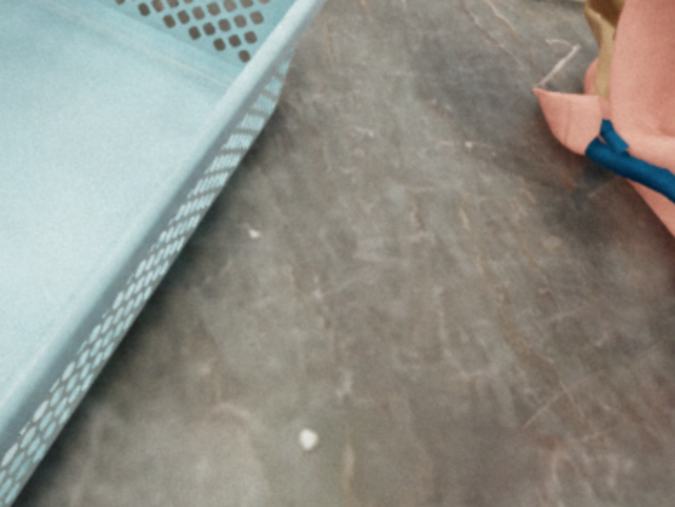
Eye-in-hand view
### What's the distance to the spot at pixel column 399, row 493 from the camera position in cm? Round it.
~25 centimeters

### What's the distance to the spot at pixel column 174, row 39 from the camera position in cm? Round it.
~35 centimeters

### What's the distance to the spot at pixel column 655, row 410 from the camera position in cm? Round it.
~29 centimeters

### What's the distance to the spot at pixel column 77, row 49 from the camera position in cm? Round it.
~34 centimeters

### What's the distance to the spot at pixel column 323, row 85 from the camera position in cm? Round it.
~37 centimeters

